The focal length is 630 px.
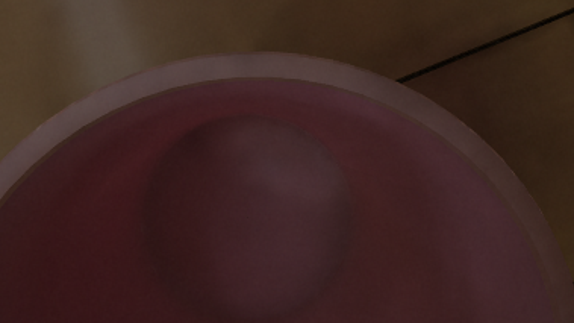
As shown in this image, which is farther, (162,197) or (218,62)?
(162,197)

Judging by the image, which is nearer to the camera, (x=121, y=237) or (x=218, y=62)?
(x=218, y=62)

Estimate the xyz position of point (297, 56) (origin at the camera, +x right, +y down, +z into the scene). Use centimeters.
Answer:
(0.1, -1.2, 6.9)

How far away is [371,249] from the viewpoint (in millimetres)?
150

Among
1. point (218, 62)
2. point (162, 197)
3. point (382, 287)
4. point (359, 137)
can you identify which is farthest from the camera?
point (162, 197)

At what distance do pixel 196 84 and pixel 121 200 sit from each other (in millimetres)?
78

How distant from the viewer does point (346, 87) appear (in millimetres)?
70

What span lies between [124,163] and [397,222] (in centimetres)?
5.6

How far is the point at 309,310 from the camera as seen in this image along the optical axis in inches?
6.54

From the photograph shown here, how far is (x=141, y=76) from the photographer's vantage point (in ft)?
0.222

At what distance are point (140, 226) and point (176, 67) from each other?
0.338 ft

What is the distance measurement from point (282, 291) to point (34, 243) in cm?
9.1

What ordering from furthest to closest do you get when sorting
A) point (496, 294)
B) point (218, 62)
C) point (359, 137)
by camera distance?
point (359, 137) > point (496, 294) > point (218, 62)

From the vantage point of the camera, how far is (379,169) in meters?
0.123

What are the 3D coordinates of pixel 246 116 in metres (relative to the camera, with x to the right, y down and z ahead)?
(-0.011, -0.012, 0.165)

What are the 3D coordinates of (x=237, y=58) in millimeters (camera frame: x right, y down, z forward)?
(-6, -11, 68)

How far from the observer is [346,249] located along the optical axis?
0.556 feet

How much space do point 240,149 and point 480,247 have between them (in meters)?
0.088

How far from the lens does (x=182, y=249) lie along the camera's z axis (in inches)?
6.63

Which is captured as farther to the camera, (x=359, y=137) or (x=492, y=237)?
(x=359, y=137)

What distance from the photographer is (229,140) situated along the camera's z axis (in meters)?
0.166

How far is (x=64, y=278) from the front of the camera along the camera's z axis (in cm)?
11.0

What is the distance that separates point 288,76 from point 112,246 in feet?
0.278
